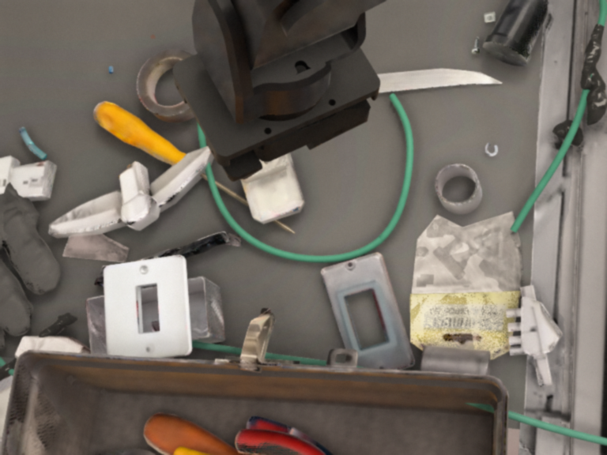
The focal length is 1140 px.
### What's the depth to the white switch cover plate near [174, 270] (centimeters)? Round it.
85 cm

### what depth is the white plastic fitting near [103, 216] at
(in centimeters) Round it.
90 cm

### I'd like the distance from the camera to the gray tape roll near [175, 116]. (in centimeters) Round it.
91 cm

